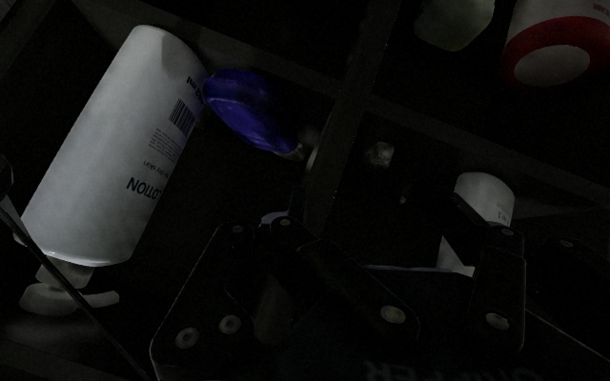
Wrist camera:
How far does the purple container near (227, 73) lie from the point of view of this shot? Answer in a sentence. The distance between the lens and the purple container near (227, 73) is 237 mm.
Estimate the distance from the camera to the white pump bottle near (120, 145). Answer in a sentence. The white pump bottle near (120, 145) has a depth from the camera of 202 mm.
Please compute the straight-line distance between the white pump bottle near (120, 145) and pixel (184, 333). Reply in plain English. Straight-line distance, the white pump bottle near (120, 145) to pixel (184, 333): 181 mm.
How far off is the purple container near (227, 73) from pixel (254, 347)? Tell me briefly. Straight-line distance, pixel (254, 347) to the purple container near (227, 73): 220 mm.
